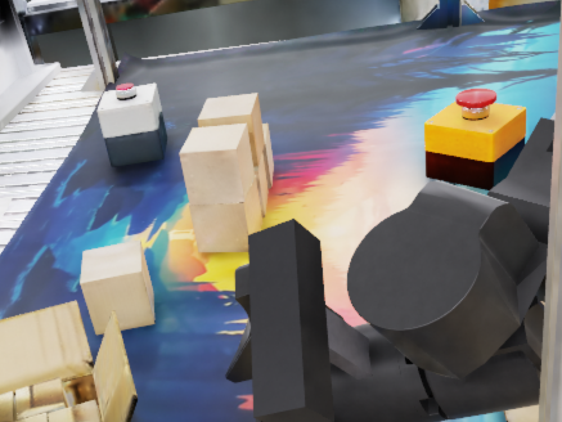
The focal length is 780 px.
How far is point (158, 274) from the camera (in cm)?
80.6
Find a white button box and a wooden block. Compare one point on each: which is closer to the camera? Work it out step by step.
White button box: pixel (133, 111), depth ≈ 100.5 cm
Wooden block: pixel (121, 284), depth ≈ 70.7 cm
Compare the depths: 70.7 < 100.5
Closer: wooden block
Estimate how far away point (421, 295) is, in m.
0.309
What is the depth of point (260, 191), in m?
0.840
